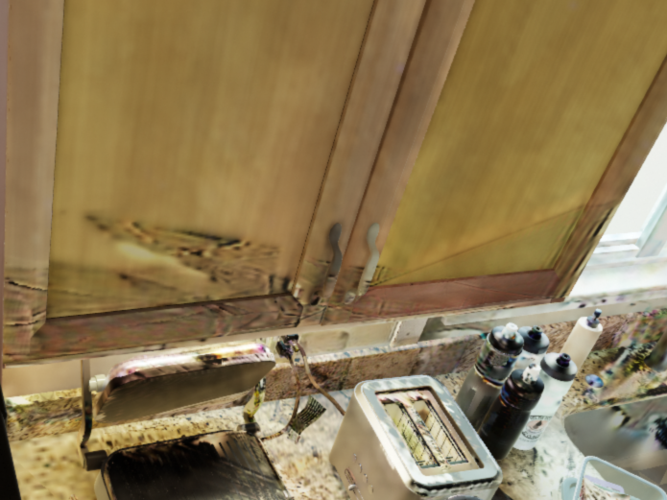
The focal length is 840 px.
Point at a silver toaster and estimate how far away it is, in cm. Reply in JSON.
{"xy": [387, 420], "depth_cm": 142.2}
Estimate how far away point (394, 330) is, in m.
1.719
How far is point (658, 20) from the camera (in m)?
0.981
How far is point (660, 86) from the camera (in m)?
1.046
